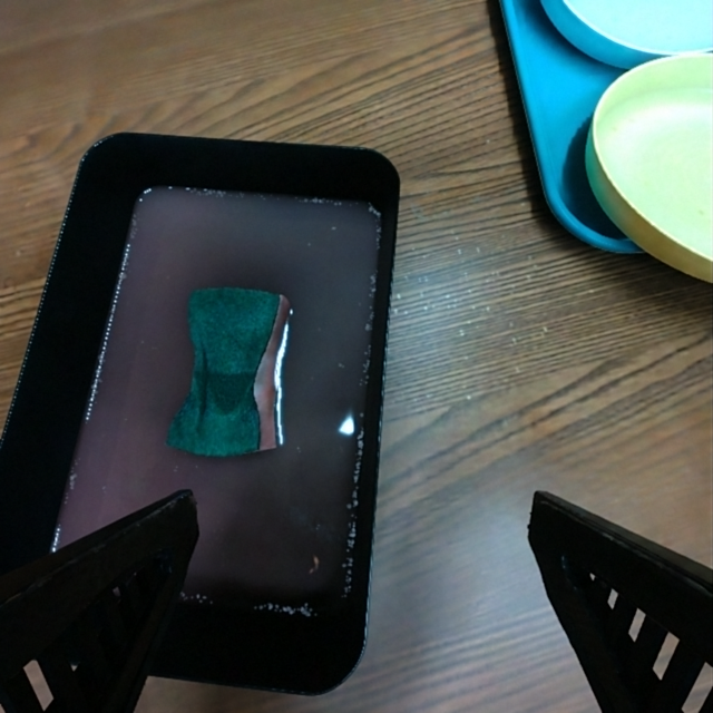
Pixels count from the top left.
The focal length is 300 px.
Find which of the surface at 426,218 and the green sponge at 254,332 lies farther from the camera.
The surface at 426,218.
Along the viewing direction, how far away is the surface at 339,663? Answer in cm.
About 13.2 centimeters.
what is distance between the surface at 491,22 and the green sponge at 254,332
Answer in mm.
About 314 millimeters.
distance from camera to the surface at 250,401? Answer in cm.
About 16.2 centimeters.
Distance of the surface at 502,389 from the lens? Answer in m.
About 0.188 meters.
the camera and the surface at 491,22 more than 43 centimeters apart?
No.
